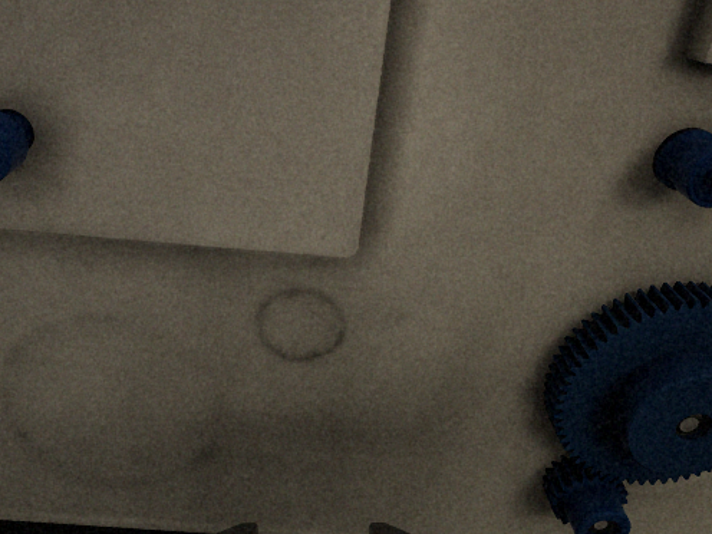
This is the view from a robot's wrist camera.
What is the Euclidean distance between the small blue gear at column 587, row 506 and the small blue cylinder at column 2, row 141? Answer in a sentence.
That's roughly 172 mm.
Find the real distance, not the image one, between the large blue gear at column 676, row 350 and pixel column 114, row 533. Tell me briefly.
185 mm
In terms of depth, which comes first from the camera: the small blue gear at column 587, row 506 or pixel column 134, row 141? Answer in a sentence.
The nearer one is pixel column 134, row 141.
